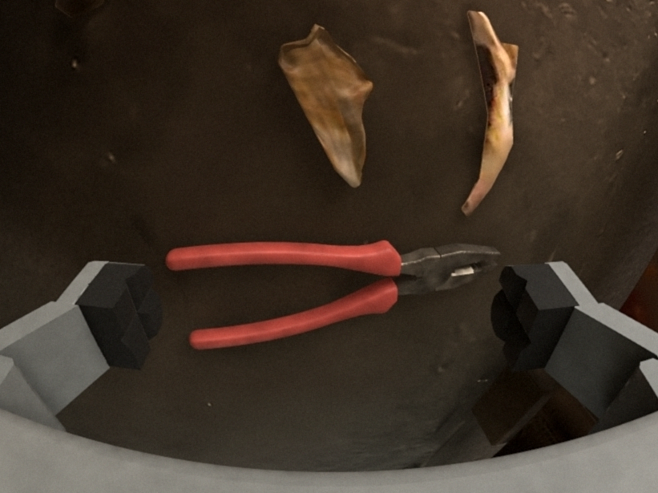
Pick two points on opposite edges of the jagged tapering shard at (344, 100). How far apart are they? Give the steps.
Physical size: about 3.6 cm
Edges: (308, 120), (374, 85)
Size in pixels = sqrt((374 - 308)^2 + (120 - 85)^2) = 75 px
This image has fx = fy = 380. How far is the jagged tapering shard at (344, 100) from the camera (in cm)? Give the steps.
Depth = focal length * physical size / size in pixels = 380 * 3.6 / 75 = 18.2 cm
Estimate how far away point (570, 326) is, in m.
0.061
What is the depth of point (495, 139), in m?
0.208
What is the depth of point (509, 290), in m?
0.073
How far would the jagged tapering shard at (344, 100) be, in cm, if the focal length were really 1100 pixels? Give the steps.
Depth = focal length * physical size / size in pixels = 1100 * 3.6 / 75 = 52.8 cm
